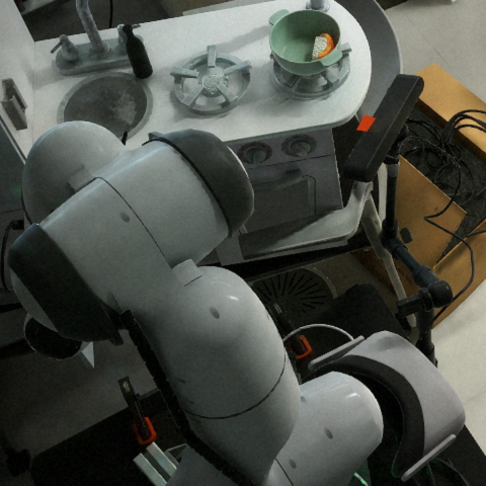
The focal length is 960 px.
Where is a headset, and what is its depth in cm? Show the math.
Location: (411, 387)
Edges: (350, 342), (440, 452)
Span in the image = sqrt((440 - 350)**2 + (452 - 342)**2) = 142 px
Real span ~ 20.4 cm
Depth = focal length * real span / span in the image = 960 * 20.4 / 142 = 137.9 cm
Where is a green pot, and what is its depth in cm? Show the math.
Location: (284, 39)
Edges: (269, 43), (341, 40)
Span in the image = sqrt((341 - 269)**2 + (43 - 40)**2) = 72 px
Real span ~ 11.9 cm
Depth = focal length * real span / span in the image = 960 * 11.9 / 72 = 158.7 cm
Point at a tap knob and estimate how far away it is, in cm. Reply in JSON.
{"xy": [68, 50], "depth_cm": 164.9}
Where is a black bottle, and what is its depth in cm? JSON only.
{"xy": [140, 55], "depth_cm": 161.2}
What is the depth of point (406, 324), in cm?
232.1
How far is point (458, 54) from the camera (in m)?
2.817
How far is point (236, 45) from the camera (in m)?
1.686
